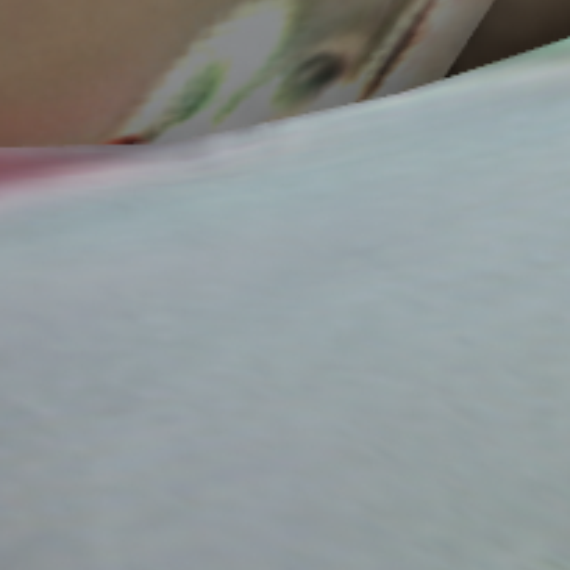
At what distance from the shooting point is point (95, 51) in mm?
87

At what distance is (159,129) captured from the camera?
10.9 centimetres

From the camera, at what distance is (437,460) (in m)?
0.040

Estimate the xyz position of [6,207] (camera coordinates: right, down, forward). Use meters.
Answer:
(-0.025, -0.007, 0.050)

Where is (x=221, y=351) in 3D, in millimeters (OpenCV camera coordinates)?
(-5, 5, 44)

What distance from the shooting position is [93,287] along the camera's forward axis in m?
0.046

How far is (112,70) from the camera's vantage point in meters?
0.092

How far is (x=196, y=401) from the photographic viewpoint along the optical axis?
0.132 feet

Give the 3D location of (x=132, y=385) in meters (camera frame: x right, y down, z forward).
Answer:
(-0.011, 0.007, 0.042)

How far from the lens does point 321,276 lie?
50mm

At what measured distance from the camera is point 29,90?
3.39 inches

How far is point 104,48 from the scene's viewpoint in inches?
3.43
